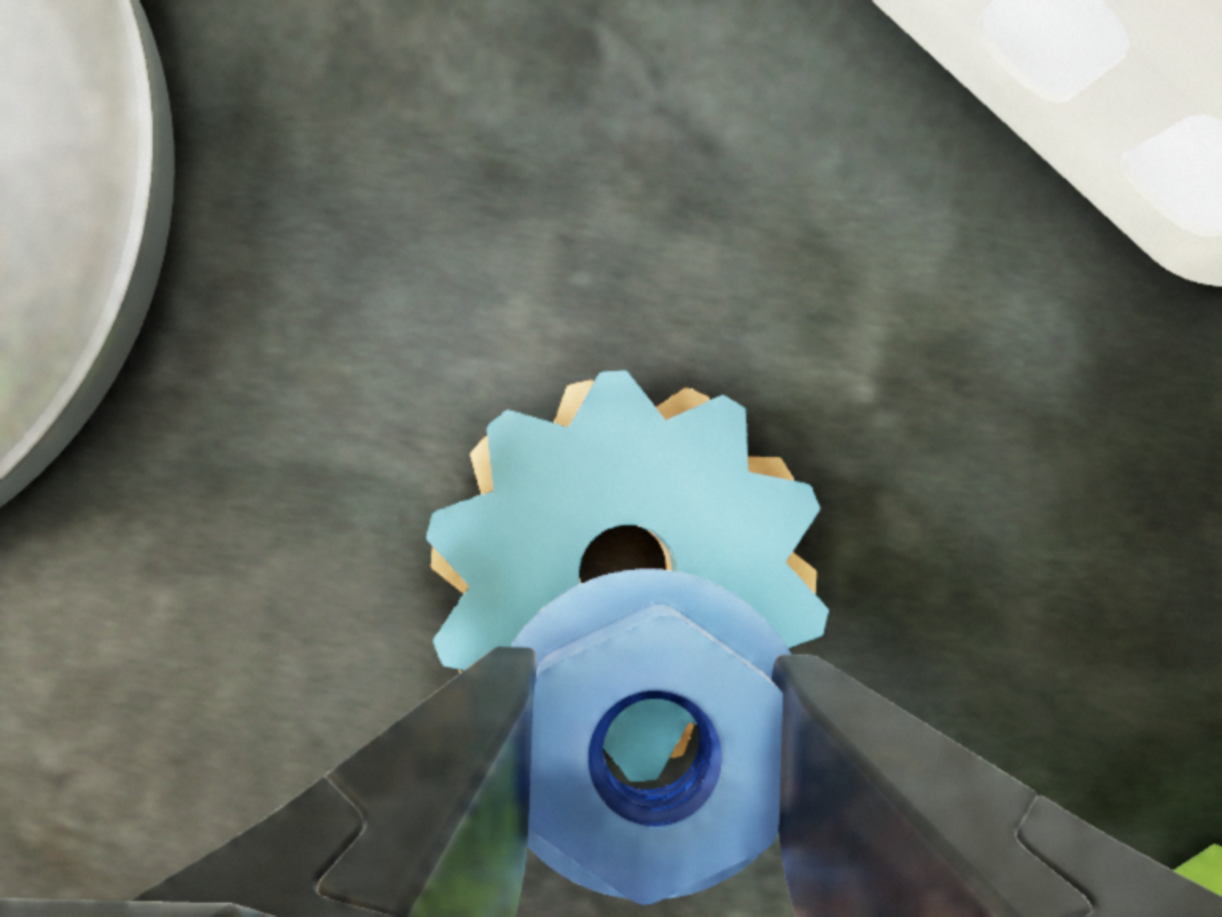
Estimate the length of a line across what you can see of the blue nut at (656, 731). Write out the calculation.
Actual size ≈ 3.2 cm
Edges: (644, 570), (670, 897)
Size in the image = √((670 − 644)² + (897 − 570)²) = 328 px
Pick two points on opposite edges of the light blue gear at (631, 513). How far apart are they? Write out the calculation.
Actual size ≈ 5.1 cm
Edges: (428, 527), (817, 501)
Size in the image = √((817 − 428)² + (527 − 501)²) = 390 px
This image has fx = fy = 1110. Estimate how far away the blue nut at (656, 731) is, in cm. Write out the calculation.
Depth = focal length × actual size / size in the image = 1110 × 3.2 / 328 = 10.8 cm
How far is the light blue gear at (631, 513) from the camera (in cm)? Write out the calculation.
Depth = focal length × actual size / size in the image = 1110 × 5.1 / 390 = 14.5 cm
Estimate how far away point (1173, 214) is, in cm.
14.5
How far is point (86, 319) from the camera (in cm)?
14.6
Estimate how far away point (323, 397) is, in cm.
16.2
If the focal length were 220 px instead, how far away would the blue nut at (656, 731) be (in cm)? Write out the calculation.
Depth = focal length × actual size / size in the image = 220 × 3.2 / 328 = 2.1 cm
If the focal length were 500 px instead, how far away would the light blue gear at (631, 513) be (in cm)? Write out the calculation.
Depth = focal length × actual size / size in the image = 500 × 5.1 / 390 = 6.5 cm
